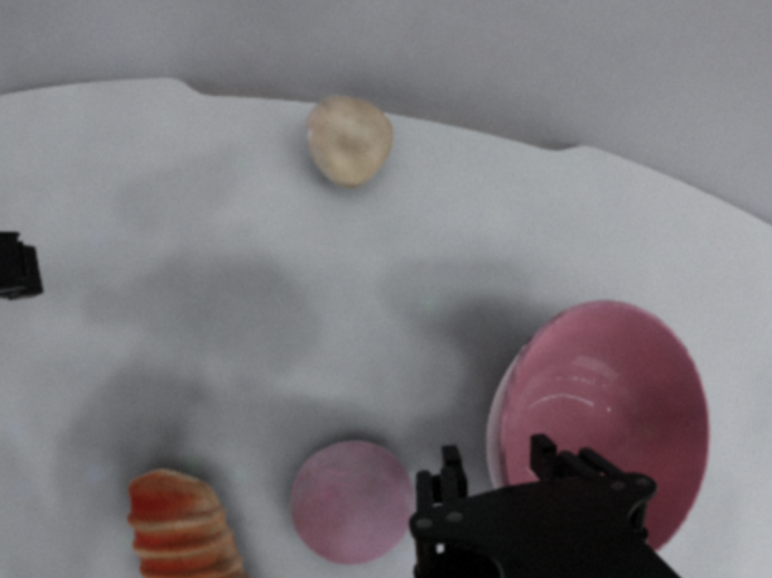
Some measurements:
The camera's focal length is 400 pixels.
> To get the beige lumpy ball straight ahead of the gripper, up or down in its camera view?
up
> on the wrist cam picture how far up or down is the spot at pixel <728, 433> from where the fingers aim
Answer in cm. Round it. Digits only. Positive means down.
5
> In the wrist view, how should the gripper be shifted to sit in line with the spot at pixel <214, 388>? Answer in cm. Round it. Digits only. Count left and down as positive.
16, -2
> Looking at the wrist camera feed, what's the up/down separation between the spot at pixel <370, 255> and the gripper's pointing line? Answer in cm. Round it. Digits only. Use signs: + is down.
-11
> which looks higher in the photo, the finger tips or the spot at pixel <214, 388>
the spot at pixel <214, 388>
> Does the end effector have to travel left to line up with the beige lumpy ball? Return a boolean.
true
